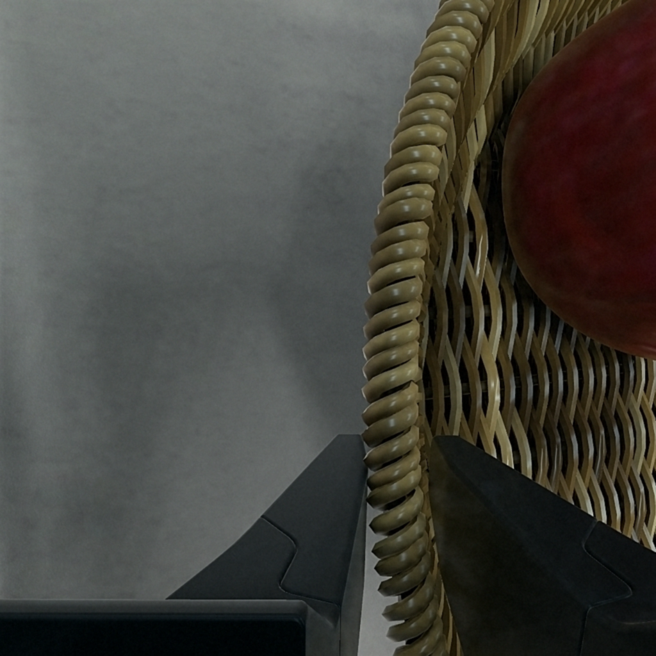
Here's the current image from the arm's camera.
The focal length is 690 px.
Range to the spot at pixel (553,351)? Use a full sentence. The spot at pixel (553,351) has a depth from the camera of 161 mm.
Need depth of the spot at pixel (181,560) from the camera. Use a full sentence. Relative to the camera, the spot at pixel (181,560) sits at a depth of 205 mm.
Report the depth value at the spot at pixel (101,363). Use a full sentence. The spot at pixel (101,363) lies at roughly 199 mm from the camera.
How far does the spot at pixel (286,186) lie from the point of view of this shot? Use a full sentence. The spot at pixel (286,186) sits 235 mm from the camera.
